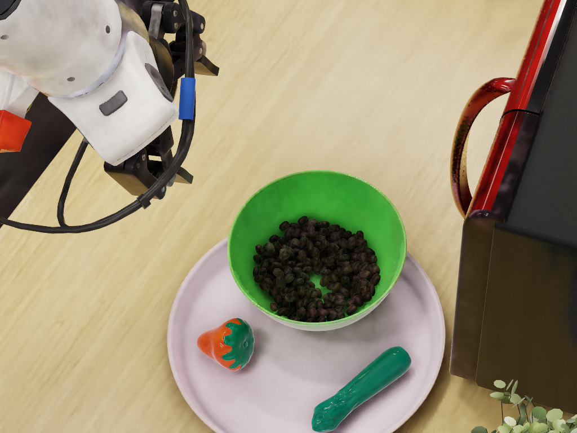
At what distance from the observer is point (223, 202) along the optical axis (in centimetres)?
174.2

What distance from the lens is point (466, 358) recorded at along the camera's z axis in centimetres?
157.0

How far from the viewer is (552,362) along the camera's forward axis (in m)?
1.519

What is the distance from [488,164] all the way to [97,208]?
0.474m

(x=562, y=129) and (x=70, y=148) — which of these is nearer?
(x=562, y=129)

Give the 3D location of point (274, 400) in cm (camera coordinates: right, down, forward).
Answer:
(-1.2, 16.1, 162.5)

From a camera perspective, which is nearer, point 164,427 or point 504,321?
point 504,321

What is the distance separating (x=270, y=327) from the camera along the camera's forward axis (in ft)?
5.459

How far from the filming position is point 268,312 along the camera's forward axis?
1593 mm

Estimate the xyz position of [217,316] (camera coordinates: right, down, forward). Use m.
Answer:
(-0.064, 0.090, 1.673)

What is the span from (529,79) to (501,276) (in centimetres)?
15.4

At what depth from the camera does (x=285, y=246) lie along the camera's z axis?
1680mm

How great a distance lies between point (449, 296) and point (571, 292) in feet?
0.880

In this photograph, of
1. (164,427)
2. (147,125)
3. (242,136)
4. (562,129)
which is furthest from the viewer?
(242,136)

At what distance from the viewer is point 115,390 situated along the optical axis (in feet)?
5.384

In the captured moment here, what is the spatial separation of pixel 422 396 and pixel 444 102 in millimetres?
331

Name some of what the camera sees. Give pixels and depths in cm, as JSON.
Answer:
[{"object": "green plant", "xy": [556, 425], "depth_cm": 138.9}]

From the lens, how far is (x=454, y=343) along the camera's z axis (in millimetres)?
1554
